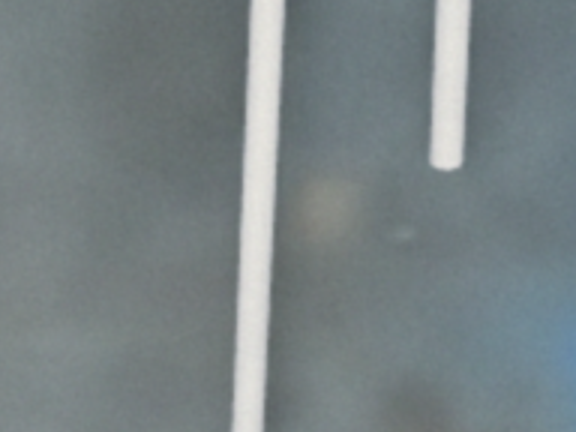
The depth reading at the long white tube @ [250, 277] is 161 millimeters.
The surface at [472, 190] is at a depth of 162 millimeters.
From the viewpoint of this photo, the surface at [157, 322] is 166 millimeters away.
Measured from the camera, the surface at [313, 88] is 157 millimeters away.
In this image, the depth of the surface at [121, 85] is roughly 156 millimeters.
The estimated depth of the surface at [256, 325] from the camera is 163 millimeters.
